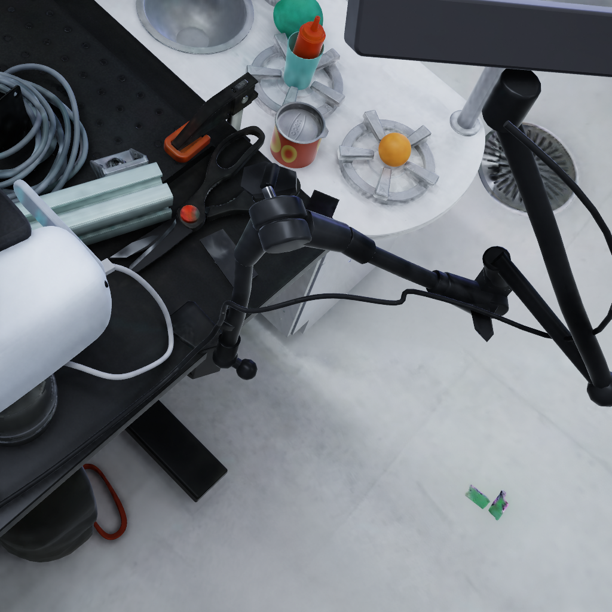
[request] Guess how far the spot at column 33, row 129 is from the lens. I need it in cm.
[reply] 74.7
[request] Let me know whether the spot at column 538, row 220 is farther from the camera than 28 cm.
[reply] yes
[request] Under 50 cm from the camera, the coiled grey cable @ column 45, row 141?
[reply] no
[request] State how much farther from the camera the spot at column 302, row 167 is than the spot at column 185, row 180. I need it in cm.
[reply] 33.7
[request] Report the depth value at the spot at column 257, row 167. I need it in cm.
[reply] 55.0
